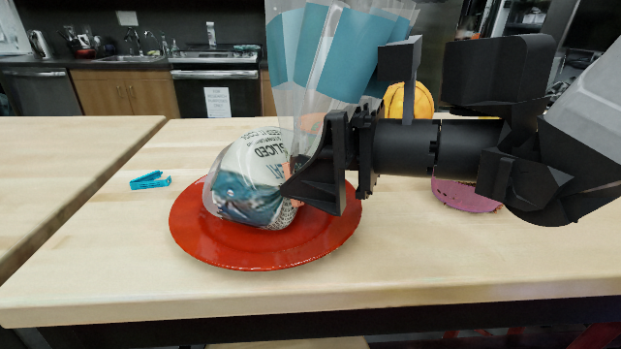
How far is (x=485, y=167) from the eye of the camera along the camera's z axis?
0.221m

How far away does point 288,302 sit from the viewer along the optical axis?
1.011 ft

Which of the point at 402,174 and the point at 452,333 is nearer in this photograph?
the point at 402,174

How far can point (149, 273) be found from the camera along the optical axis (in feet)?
1.028

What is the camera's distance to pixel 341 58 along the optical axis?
231mm

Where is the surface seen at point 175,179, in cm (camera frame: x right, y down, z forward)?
(-23.6, 1.0, 49.8)

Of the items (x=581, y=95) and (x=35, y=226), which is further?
(x=35, y=226)

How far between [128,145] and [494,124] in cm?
66.6

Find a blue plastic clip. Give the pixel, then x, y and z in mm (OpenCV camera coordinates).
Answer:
[147,183], at (-268, 15, 466)

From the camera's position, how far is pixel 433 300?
32.7 centimetres

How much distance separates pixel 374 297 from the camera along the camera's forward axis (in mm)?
316

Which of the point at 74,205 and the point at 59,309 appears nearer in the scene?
the point at 59,309

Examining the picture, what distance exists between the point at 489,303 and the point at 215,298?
0.330 metres

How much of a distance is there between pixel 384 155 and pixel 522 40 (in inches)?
4.93

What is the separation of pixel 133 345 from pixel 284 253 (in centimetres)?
23.1

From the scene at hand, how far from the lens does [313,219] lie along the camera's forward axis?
0.400 meters

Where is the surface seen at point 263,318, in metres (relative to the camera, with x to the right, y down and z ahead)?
(-0.057, 0.174, 0.343)

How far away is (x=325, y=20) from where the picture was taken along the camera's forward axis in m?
0.233
